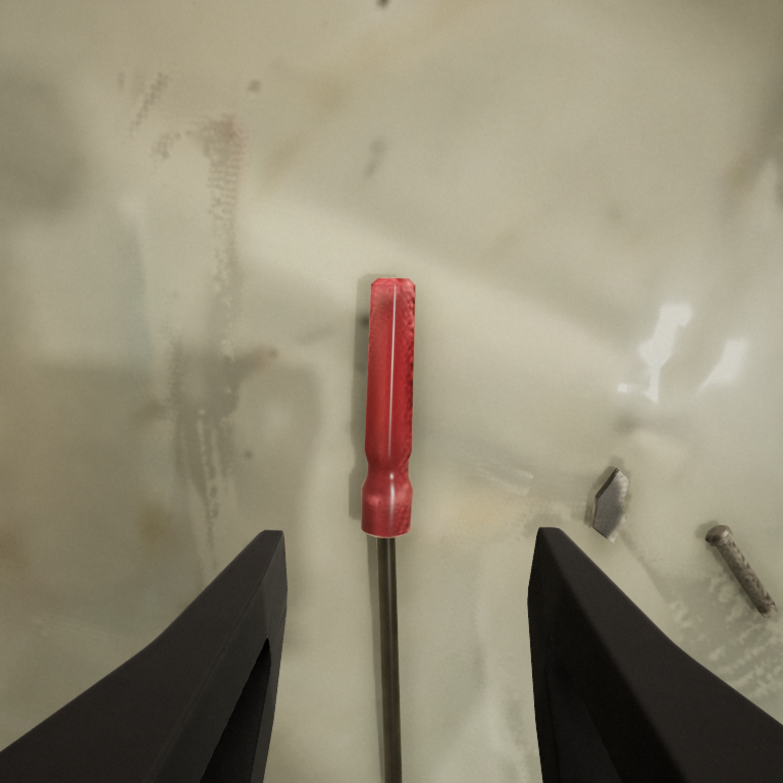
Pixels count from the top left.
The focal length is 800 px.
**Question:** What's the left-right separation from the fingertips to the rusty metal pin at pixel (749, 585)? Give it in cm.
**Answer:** 8.7 right

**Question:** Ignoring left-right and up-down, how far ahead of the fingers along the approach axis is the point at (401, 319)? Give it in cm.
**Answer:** 8.6

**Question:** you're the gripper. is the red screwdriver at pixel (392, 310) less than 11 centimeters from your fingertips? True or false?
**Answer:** true

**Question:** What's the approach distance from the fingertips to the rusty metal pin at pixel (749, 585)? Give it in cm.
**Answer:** 6.6

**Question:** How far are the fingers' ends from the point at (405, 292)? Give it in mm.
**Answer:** 89

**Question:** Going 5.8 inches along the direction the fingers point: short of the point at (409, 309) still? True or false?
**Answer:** false

